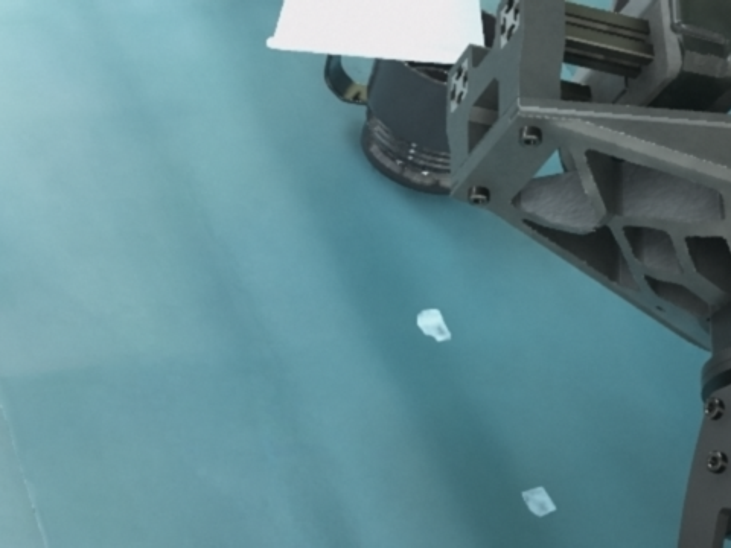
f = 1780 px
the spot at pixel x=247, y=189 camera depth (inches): 31
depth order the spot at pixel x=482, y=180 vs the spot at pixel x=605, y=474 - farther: spot at pixel x=605, y=474
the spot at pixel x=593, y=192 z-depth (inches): 15
